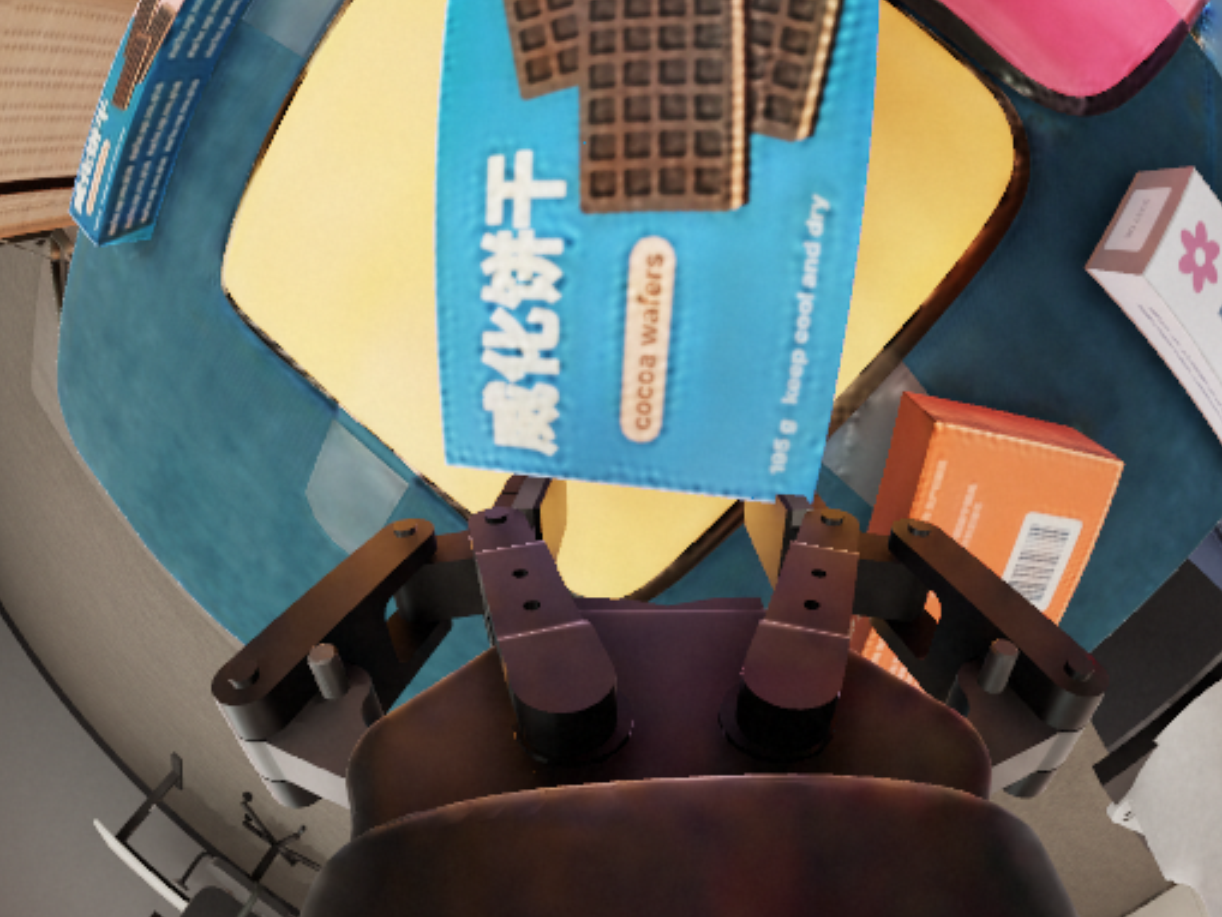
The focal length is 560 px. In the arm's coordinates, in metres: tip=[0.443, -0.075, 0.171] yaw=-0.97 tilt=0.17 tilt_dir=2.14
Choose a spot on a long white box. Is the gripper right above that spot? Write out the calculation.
Long white box: pixel (1182, 274)
Going straight down, the gripper lands at: (684, 414)
Error right in the image ≈ 0.190 m
Error up in the image ≈ 0.083 m
Image right, in the arm's axes = (cos(yaw), sin(yaw)) = (cos(-0.97), sin(-0.97)) = (0.565, -0.825)
Image up, in the arm's axes = (-sin(yaw), cos(yaw)) = (0.825, 0.565)
Move = error right × image right + error up × image up = 0.190 × (0.565, -0.825) + 0.083 × (0.825, 0.565) = (0.176, -0.110) m
New position = tip + move = (0.443, -0.075) + (0.176, -0.110) = (0.619, -0.185) m
Length of the move = √(0.176² + (-0.110)²) = 0.208 m
Lined up (within 0.02 m)? 0.208 ≥ 0.02, so no
